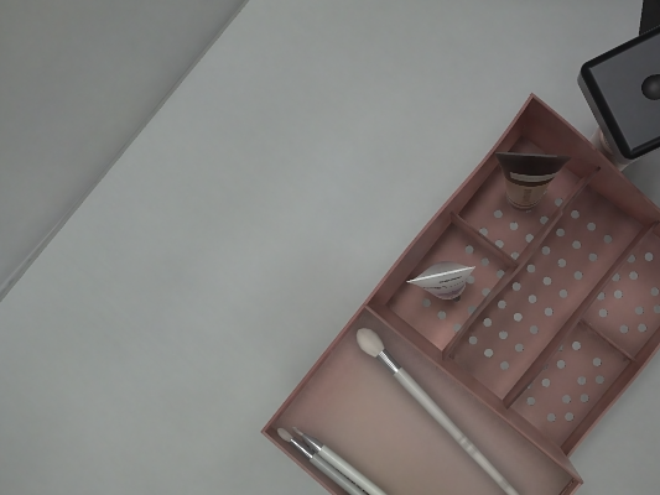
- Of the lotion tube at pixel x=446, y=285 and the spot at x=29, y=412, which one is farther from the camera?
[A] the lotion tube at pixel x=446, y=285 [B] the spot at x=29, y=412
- [B]
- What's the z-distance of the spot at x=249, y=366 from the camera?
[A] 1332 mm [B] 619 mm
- [B]
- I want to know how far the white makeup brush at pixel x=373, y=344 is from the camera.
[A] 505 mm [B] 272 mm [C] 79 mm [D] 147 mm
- [A]
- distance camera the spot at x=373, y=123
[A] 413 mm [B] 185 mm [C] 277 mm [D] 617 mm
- [D]
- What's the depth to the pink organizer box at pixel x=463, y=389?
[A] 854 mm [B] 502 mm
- [B]
